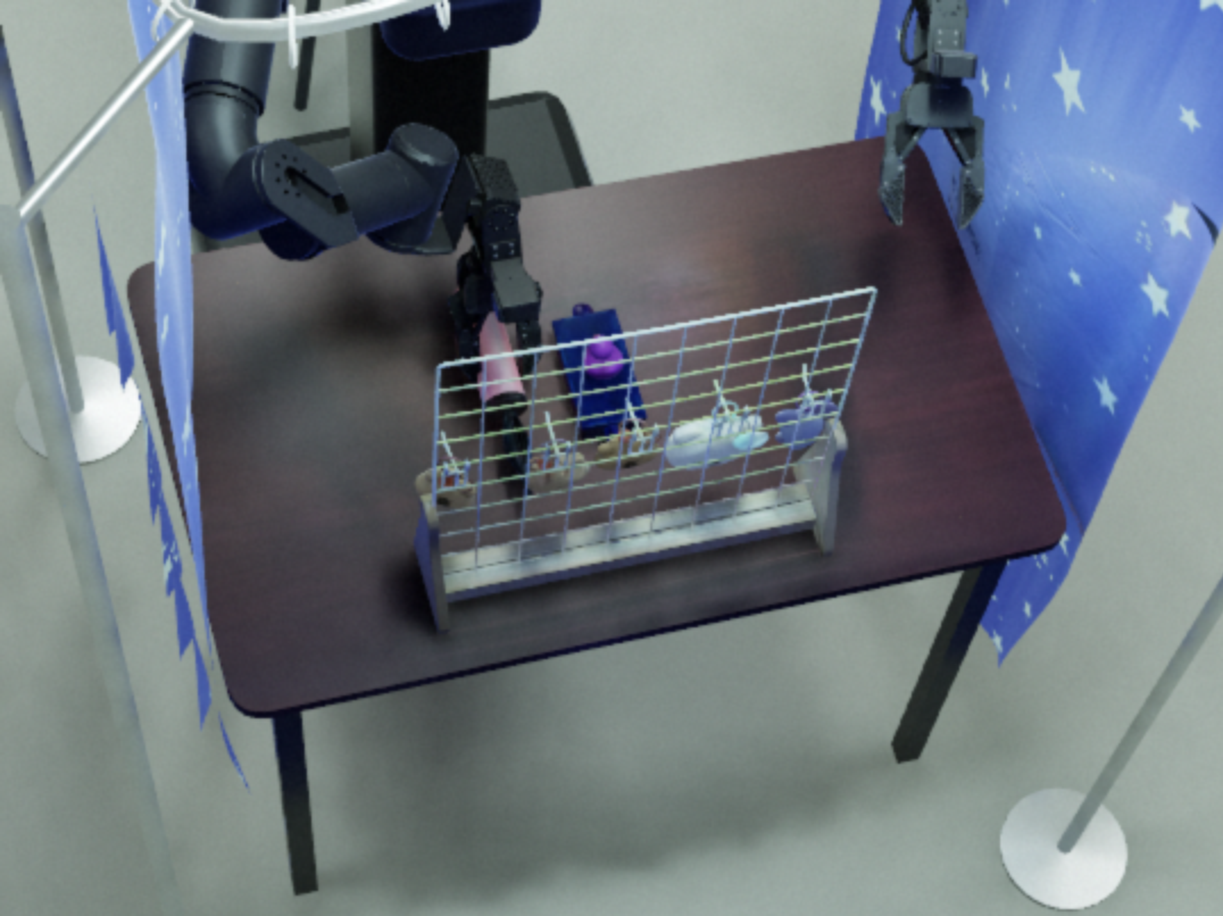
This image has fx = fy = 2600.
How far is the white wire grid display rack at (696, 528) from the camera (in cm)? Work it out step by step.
Physical span: about 47.3 cm
Edge pixels: (420, 501), (843, 427)
Span in pixels = sqrt((843 - 420)^2 + (501 - 427)^2) = 429 px
Depth = focal length * physical span / span in pixels = 2600 * 47.3 / 429 = 286.7 cm
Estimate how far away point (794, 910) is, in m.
3.574
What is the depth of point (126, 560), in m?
3.706
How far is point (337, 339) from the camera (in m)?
3.052
